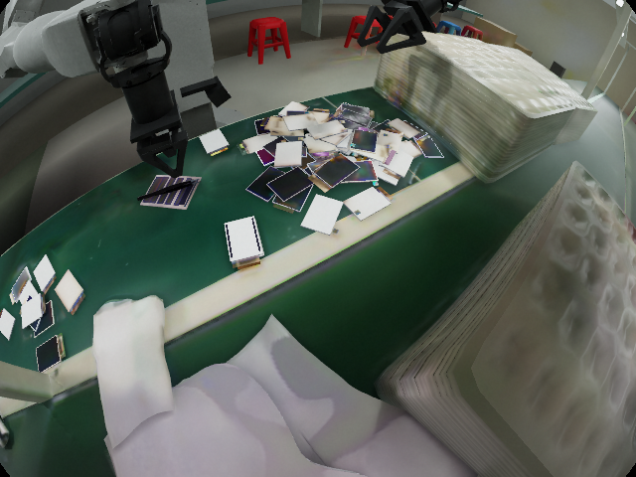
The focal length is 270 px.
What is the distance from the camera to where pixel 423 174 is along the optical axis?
453 millimetres

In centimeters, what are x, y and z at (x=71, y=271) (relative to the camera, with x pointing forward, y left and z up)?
(30.9, 40.9, -5.5)

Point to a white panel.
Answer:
(293, 153)

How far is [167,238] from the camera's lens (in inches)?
13.98

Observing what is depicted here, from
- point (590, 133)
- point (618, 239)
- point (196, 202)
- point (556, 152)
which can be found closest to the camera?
point (618, 239)

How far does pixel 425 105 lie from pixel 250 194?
409 mm

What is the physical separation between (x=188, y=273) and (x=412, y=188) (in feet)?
1.22

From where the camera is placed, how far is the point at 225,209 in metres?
0.39

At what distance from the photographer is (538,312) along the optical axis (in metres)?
0.14

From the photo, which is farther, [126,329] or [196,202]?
[196,202]

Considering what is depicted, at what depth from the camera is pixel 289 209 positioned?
0.39 metres

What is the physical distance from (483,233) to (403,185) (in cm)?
16.3

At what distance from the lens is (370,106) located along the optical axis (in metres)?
0.56

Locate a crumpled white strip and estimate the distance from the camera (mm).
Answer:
(125, 328), 265 mm

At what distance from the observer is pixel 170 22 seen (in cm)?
45.6

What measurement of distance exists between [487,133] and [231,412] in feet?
1.84

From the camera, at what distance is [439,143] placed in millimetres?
510

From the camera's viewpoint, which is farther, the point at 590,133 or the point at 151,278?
the point at 590,133

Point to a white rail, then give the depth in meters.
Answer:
(263, 273), 0.335 meters

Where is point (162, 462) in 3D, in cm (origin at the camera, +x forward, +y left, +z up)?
(17.2, 15.9, -22.9)
